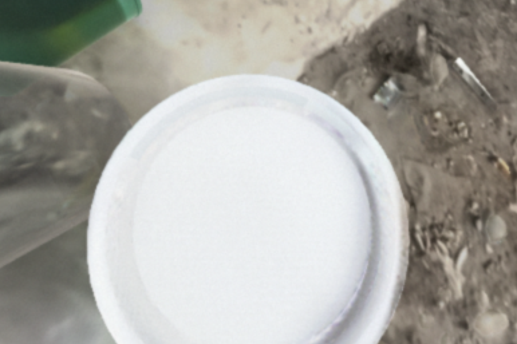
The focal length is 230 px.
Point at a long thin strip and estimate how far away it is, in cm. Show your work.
Position in the image: (472, 80)
Opposite edges: (455, 60), (495, 111)
Size in the image = √((495 − 455)² + (111 − 60)²) = 65 px
Physical size ≈ 12.6 cm
Distance = focal length × physical size / size in the image = 230 × 12.6 / 65 = 44.6 cm
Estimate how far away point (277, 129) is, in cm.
17.4
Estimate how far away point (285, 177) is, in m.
0.166
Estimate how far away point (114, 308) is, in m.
0.133
